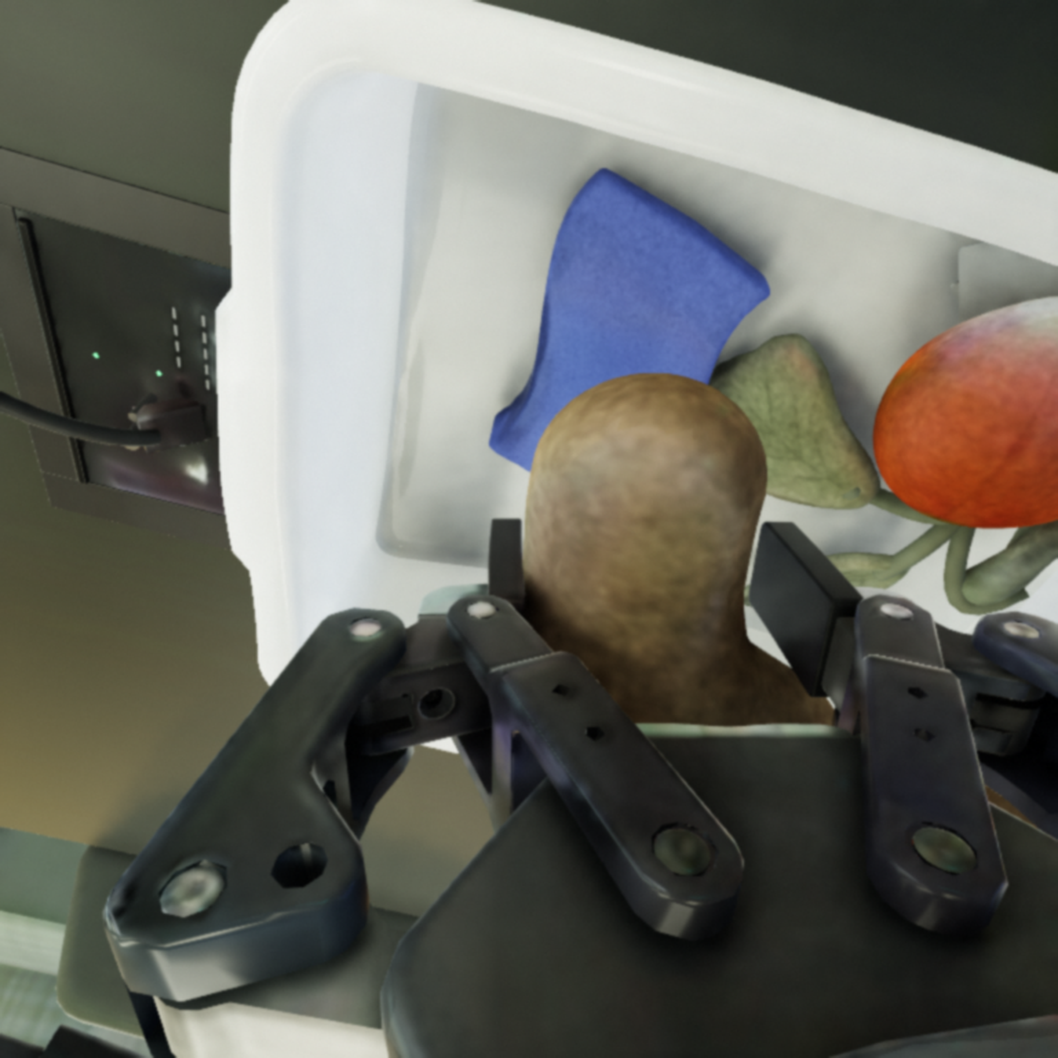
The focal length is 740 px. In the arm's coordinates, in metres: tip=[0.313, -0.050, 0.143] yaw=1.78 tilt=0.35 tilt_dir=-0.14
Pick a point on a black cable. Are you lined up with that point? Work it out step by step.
Black cable: at (94, 436)
Spot straight below the gripper: (635, 308)
Error right in the image ≈ -0.215 m
Error up in the image ≈ -0.070 m
Image right, in the arm's axes = (cos(yaw), sin(yaw)) = (cos(1.78), sin(1.78)) = (-0.208, 0.978)
Image up, in the arm's axes = (-sin(yaw), cos(yaw)) = (-0.978, -0.208)
Move = error right × image right + error up × image up = -0.215 × (-0.208, 0.978) + (-0.070) × (-0.978, -0.208) = (0.113, -0.196) m
Goal = tip + move = (0.313, -0.050) + (0.113, -0.196) = (0.426, -0.246) m
Distance to move = √(0.113² + (-0.196)²) = 0.226 m
Lined up (within 0.02 m)? 0.226 ≥ 0.02, so no
